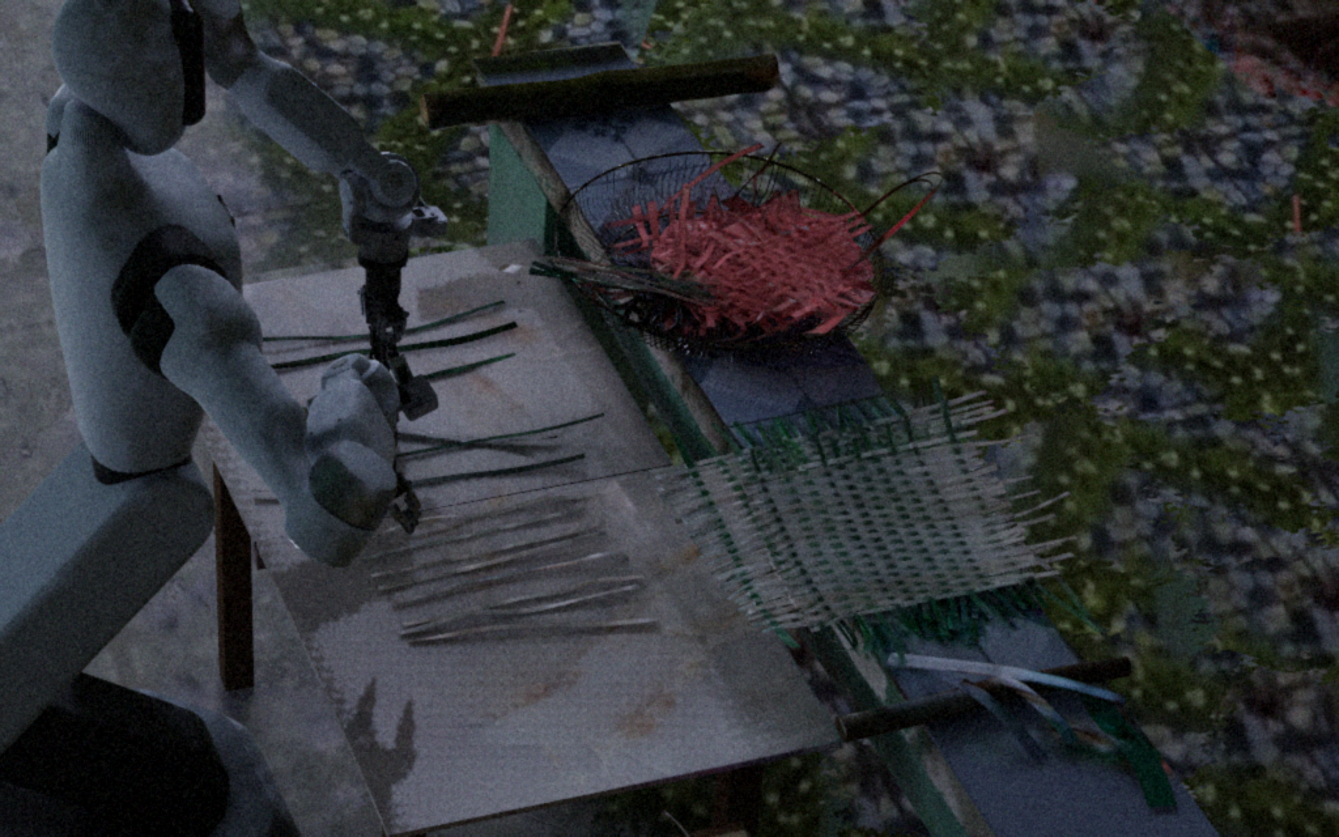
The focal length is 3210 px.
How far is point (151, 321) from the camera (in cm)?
364.8
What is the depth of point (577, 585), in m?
4.209
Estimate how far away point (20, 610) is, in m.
3.995
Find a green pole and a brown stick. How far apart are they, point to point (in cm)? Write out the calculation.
Green pole: at (434, 109), depth ≈ 479.9 cm
Brown stick: at (879, 726), depth ≈ 384.7 cm
Difference across the image ≈ 102.6 cm
Depth difference = 479.9 − 384.7 = 95.2 cm
Total distance = √(difference across the image² + depth difference²) = √(102.6² + 95.2²) = 140.0 cm
